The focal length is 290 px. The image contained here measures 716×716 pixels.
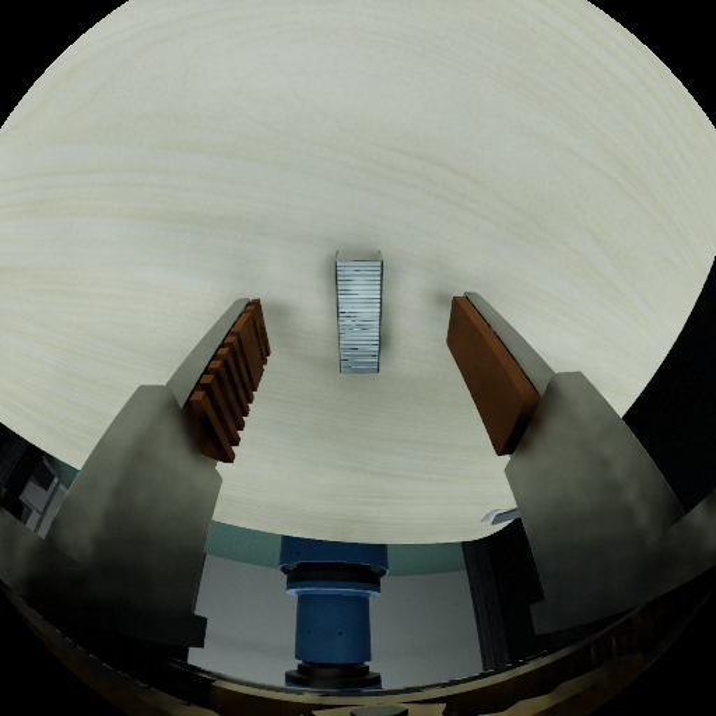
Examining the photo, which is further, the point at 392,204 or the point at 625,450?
the point at 392,204

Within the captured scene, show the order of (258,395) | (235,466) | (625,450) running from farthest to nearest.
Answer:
(235,466)
(258,395)
(625,450)

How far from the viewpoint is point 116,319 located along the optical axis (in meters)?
0.083

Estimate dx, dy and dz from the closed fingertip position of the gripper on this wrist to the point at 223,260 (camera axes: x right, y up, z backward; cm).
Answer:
(-3.9, 1.9, -0.1)

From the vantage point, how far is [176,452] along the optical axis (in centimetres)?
3.5

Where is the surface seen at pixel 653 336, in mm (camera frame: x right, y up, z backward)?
(147, 11, -92)

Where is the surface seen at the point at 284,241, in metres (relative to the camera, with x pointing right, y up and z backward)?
(-0.020, 0.031, -0.073)

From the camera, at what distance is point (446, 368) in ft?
0.324

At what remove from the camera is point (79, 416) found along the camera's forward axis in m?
0.115

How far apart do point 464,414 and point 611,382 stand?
0.276ft

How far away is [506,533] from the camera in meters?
1.183

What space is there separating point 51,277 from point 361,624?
43.7 centimetres

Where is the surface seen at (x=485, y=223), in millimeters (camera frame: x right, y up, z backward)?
(35, 37, -70)

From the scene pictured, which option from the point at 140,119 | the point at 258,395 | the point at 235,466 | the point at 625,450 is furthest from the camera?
the point at 235,466

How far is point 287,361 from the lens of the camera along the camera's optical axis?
96 mm

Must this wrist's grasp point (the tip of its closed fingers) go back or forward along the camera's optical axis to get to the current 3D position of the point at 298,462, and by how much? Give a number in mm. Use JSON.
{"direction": "forward", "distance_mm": 56}

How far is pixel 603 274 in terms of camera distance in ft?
0.251

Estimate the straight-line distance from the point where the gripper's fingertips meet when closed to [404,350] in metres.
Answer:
0.027

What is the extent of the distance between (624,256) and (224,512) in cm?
25.8

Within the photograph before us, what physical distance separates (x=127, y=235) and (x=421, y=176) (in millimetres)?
89

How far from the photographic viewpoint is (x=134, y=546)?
22 mm

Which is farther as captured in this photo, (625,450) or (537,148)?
(537,148)

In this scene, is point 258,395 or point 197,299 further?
point 258,395

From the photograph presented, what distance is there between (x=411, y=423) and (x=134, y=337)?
0.374 feet

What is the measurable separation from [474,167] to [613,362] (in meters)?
0.110

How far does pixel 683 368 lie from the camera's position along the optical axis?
0.499 metres

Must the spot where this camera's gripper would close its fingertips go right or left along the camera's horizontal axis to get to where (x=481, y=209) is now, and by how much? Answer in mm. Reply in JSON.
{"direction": "right", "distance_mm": 34}
